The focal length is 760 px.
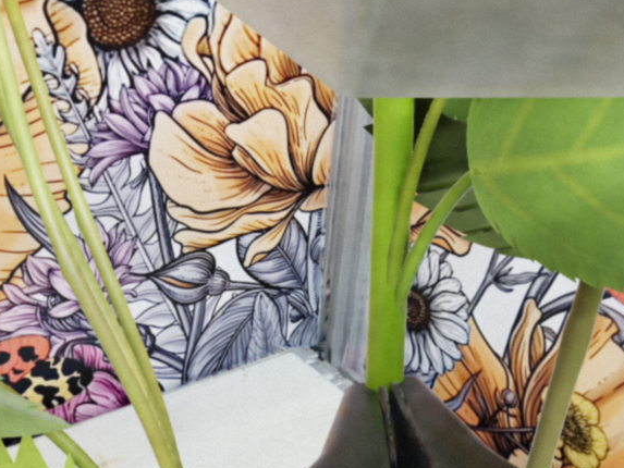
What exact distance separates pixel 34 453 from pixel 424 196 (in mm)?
91

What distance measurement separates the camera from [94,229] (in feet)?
0.49

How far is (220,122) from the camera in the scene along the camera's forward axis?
580mm

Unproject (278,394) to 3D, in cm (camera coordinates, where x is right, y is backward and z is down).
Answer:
(-2.8, -62.2, 13.1)

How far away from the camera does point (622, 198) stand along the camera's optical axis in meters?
0.08

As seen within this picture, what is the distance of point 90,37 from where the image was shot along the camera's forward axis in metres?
0.49

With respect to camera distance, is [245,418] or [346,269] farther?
[346,269]

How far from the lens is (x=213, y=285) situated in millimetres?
635

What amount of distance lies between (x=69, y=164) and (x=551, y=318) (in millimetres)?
465

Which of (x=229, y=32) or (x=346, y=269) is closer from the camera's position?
(x=229, y=32)

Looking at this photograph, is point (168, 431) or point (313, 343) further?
point (313, 343)

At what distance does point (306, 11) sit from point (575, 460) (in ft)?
1.94

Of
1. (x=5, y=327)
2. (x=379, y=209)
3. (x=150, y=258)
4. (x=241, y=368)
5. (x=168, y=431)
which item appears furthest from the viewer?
(x=241, y=368)

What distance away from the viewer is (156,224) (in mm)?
578

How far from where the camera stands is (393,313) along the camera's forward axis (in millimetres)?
111

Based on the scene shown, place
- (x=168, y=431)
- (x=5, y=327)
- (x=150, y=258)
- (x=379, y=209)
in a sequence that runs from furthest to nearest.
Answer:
1. (x=150, y=258)
2. (x=5, y=327)
3. (x=168, y=431)
4. (x=379, y=209)

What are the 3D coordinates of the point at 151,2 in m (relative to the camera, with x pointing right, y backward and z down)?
(-0.107, -0.512, -0.155)

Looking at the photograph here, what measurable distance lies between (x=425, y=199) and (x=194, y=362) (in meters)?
0.54

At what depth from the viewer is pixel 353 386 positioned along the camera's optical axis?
118 millimetres

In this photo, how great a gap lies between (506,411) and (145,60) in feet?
1.25

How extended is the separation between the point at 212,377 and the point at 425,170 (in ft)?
1.75

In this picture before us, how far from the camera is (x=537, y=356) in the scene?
568 millimetres

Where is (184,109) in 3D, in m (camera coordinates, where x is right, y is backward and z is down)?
(-0.093, -0.557, -0.091)
